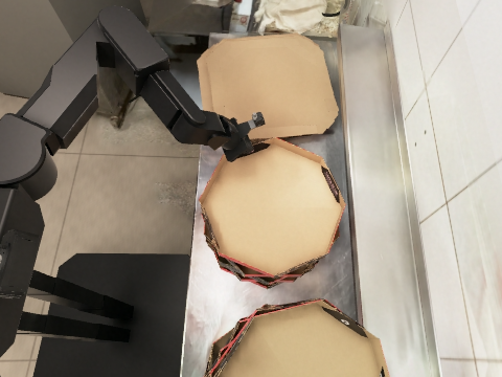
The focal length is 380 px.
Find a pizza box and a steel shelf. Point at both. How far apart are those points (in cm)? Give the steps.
Pizza box: at (270, 184), depth ≈ 103.8 cm
Steel shelf: at (391, 304), depth ≈ 97.5 cm
Gap across the image ≈ 44.2 cm
Depth gap = 103.8 - 97.5 = 6.3 cm
Total distance = sqrt(gap across the image^2 + depth gap^2) = sqrt(44.2^2 + 6.3^2) = 44.6 cm
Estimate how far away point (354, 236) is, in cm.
104.8
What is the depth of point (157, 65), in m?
0.821
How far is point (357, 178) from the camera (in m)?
1.102
